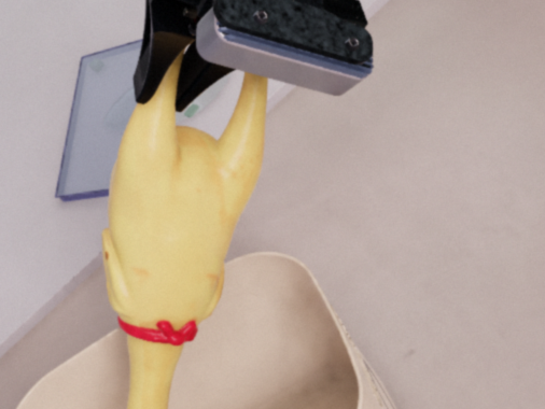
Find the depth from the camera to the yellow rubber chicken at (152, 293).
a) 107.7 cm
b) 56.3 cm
b)
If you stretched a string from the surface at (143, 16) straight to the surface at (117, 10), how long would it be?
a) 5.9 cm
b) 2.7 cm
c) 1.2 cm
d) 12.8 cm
a)
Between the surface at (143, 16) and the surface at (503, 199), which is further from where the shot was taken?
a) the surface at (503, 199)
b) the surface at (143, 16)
b)
